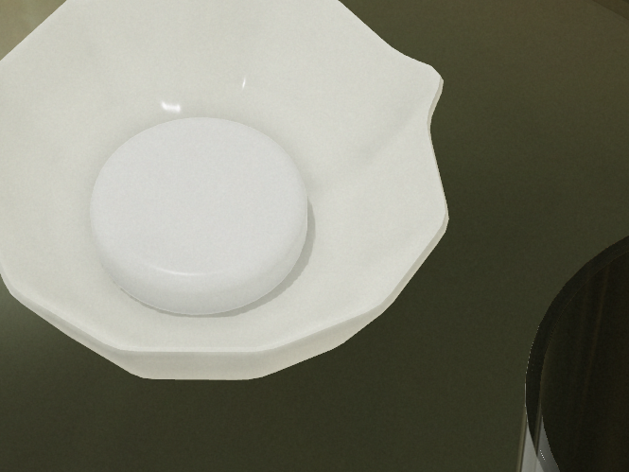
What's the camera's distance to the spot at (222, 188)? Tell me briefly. Estimated at 0.480 m.
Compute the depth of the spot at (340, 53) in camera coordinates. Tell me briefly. I'd say 0.493 m.
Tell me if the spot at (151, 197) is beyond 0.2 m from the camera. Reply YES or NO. YES.
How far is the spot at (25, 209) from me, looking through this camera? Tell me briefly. That's 0.478 m.
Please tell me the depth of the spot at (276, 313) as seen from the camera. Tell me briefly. I'd say 0.475 m.
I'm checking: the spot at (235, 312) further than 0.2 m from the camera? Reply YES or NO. YES.
